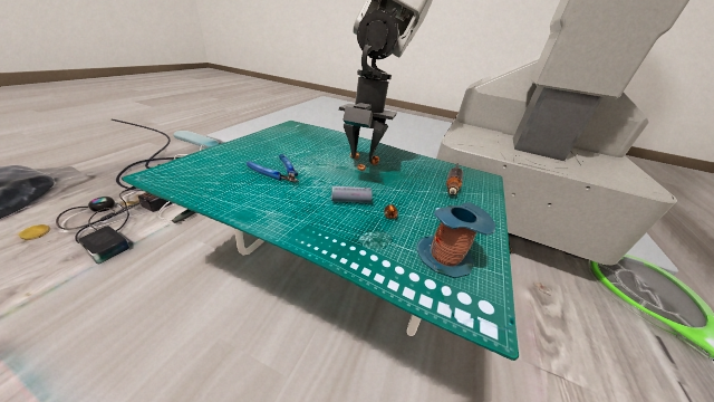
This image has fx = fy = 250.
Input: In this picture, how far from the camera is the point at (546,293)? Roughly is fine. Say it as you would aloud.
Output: Sixty-three centimetres.
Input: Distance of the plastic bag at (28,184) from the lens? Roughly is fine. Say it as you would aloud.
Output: Seventy-three centimetres.
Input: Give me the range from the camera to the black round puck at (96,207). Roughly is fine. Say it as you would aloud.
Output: Seventy centimetres.
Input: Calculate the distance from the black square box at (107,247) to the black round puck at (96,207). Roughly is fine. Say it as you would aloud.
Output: Twenty-one centimetres.
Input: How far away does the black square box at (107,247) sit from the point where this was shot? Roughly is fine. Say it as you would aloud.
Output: Fifty-seven centimetres.
